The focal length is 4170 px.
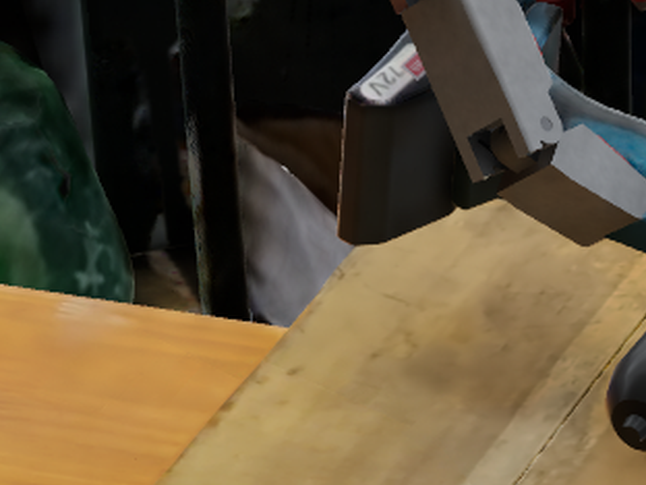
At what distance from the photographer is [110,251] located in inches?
96.23

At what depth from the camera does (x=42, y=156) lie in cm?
242.1

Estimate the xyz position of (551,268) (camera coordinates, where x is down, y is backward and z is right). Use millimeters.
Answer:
(11, -1759, 97)

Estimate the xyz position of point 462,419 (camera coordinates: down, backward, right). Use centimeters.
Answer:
(7.1, -167.3, 5.6)

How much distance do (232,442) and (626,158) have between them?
0.194 metres

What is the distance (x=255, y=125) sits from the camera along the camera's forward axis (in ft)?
8.123

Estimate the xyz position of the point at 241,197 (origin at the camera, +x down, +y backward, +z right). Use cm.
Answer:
(-2.6, -247.0, -4.8)

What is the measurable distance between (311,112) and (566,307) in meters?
0.764

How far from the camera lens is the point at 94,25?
248.5 centimetres

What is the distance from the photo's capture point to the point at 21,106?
244.1 cm

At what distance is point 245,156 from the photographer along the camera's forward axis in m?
2.452

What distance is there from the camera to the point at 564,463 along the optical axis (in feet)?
5.398

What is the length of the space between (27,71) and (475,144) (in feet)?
2.899

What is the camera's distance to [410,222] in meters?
1.685

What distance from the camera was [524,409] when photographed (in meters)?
1.677

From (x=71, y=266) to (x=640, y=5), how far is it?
786 mm

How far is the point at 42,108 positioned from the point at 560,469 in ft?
2.814
